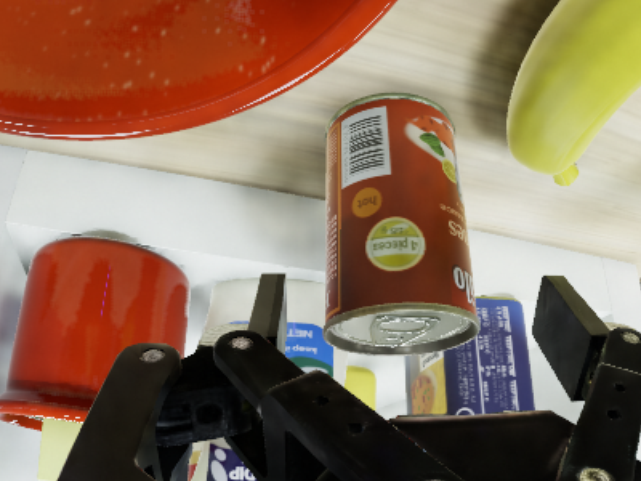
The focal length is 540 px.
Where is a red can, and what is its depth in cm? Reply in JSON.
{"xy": [385, 196], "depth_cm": 17.5}
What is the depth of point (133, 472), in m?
0.077
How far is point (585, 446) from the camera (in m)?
0.076
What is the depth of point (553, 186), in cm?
24.9
